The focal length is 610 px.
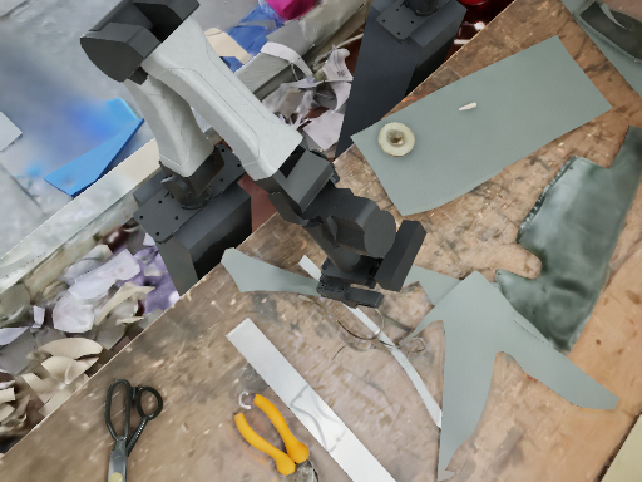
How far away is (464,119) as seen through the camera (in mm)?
1132

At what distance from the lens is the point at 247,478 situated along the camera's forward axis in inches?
34.91

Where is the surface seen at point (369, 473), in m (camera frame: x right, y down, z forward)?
(0.071, 0.341, 0.898)

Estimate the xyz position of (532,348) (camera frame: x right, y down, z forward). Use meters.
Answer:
(0.342, 0.173, 0.991)

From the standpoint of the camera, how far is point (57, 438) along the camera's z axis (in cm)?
88.2

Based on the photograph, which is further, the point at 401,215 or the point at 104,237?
the point at 104,237

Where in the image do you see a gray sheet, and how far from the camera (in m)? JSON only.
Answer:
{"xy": [445, 165], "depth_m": 1.097}

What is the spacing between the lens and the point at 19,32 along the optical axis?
2.12 metres

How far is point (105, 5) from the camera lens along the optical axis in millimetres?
2187

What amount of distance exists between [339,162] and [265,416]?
44.8 cm

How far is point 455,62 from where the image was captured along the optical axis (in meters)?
1.18

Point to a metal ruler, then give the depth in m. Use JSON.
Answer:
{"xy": [327, 437], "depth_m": 0.911}

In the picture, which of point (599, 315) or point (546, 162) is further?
point (546, 162)

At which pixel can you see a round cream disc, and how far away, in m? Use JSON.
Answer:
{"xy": [390, 139], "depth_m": 1.096}

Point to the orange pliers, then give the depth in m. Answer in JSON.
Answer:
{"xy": [304, 470], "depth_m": 0.878}

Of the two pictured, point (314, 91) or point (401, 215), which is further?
point (314, 91)

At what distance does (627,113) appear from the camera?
117.8cm

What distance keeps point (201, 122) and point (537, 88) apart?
41.57 inches

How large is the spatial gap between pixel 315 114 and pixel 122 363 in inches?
51.69

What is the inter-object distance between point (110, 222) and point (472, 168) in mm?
1127

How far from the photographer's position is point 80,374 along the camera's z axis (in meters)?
1.67
